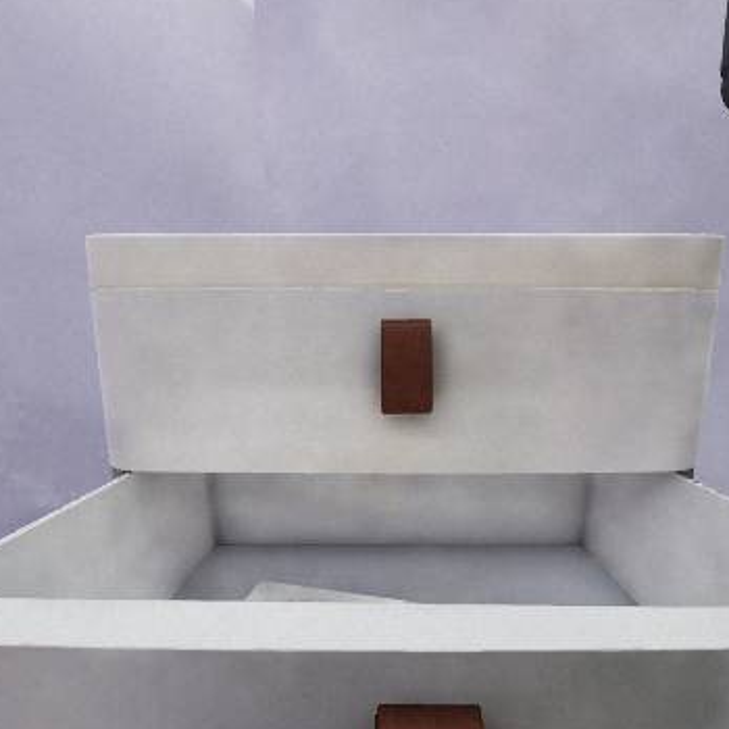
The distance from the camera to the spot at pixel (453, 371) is 0.18 metres.
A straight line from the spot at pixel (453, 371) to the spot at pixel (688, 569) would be 0.12 metres long.
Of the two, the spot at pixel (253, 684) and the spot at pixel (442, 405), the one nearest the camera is the spot at pixel (253, 684).
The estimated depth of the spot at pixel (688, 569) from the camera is 0.16 metres.
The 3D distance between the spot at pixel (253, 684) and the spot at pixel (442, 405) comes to 0.12 metres.
